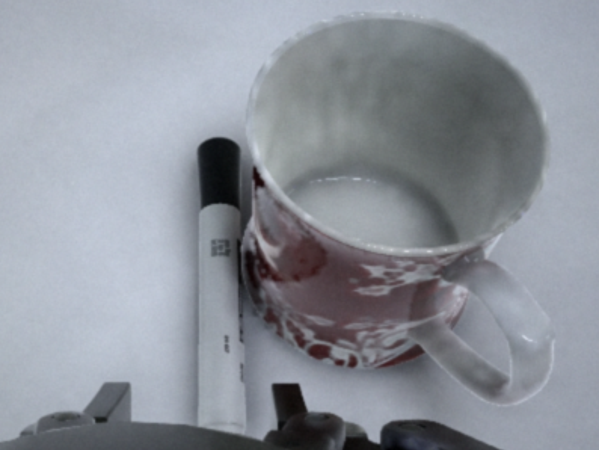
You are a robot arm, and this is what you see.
The camera sees point column 205, row 79 at a depth of 35.9 centimeters.
Checking point column 177, row 141 against point column 441, row 97, the one with less depth is point column 441, row 97.
Point column 379, row 126 lies at roughly 30.1 centimeters from the camera.
